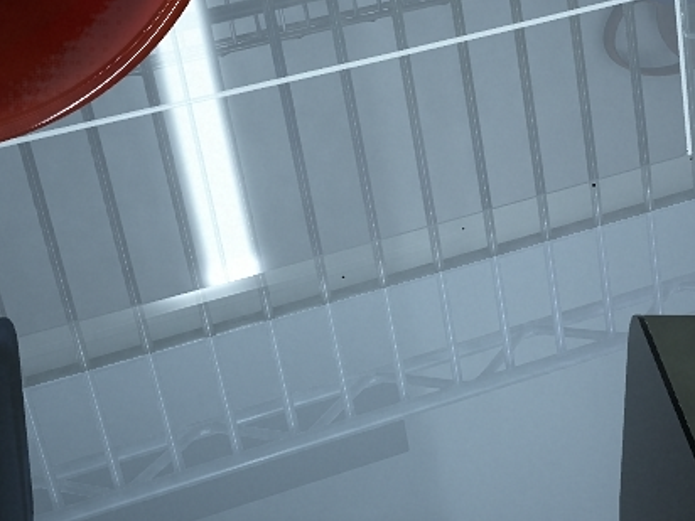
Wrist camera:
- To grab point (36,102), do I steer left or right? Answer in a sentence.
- With the gripper as reference, point (36,102) sits to the left.
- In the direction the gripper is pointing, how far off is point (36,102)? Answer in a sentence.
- Along the tool axis, point (36,102) sits beyond the tool tip by 216mm.
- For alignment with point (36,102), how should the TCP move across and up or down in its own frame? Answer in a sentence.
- The sideways and vertical offset from the gripper's axis to point (36,102) is 90mm left and 28mm down.
